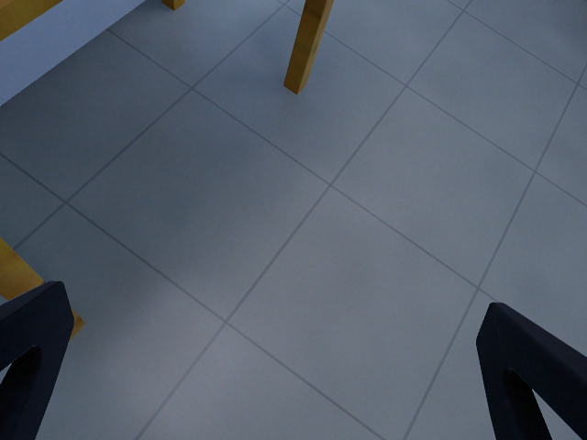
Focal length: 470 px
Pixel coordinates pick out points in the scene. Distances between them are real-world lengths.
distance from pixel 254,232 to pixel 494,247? Close to 57.8 centimeters.
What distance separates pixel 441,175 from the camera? Estimated at 117.2 centimeters.
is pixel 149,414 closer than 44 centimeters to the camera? No.
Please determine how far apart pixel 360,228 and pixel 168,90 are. Approximately 56.4 centimeters.
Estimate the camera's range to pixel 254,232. Maybe 101.0 centimeters.
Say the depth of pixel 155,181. 101.3 centimeters, roughly.
